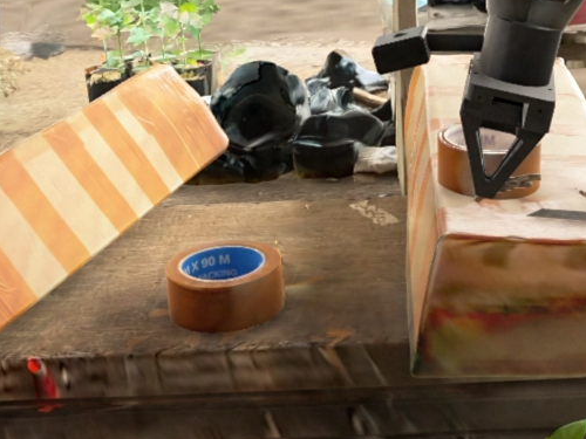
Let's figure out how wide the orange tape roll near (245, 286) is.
0.11 m
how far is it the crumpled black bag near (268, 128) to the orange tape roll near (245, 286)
1.27 m
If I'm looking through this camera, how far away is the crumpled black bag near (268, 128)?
2.35 m
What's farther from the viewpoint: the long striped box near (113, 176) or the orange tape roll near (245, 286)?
the long striped box
